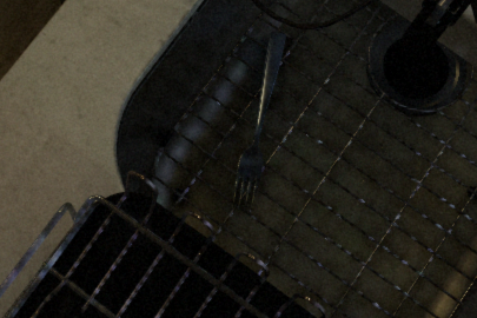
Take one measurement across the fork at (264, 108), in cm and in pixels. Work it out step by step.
Physical span ≈ 16.5 cm
Opposite edges: (248, 176), (282, 34)
Apparent span = √((282 - 248)² + (176 - 34)²) = 146 px
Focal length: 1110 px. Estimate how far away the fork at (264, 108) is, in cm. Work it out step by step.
Distance from the camera = focal length × physical span / apparent span = 1110 × 16.5 / 146 = 125.4 cm
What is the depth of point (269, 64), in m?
1.22
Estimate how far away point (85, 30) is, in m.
1.01
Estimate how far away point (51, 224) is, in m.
0.79
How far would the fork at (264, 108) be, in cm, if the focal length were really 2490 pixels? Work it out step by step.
Distance from the camera = focal length × physical span / apparent span = 2490 × 16.5 / 146 = 281.4 cm
